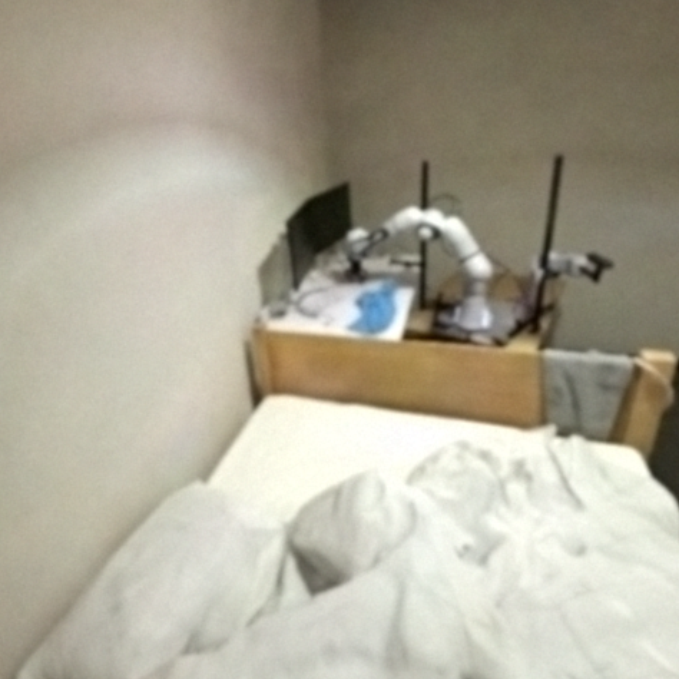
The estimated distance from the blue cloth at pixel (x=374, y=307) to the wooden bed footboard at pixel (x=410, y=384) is 0.46 m.
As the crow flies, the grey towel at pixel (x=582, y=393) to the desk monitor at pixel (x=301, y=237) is 1.40 m.
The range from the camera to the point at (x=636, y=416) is 1.81 m.
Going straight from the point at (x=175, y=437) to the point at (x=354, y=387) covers 0.86 m.
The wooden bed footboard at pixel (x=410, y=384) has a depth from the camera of 2.01 m.
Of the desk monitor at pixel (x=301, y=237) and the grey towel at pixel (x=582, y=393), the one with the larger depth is the desk monitor.
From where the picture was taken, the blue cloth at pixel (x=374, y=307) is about 2.25 m away.
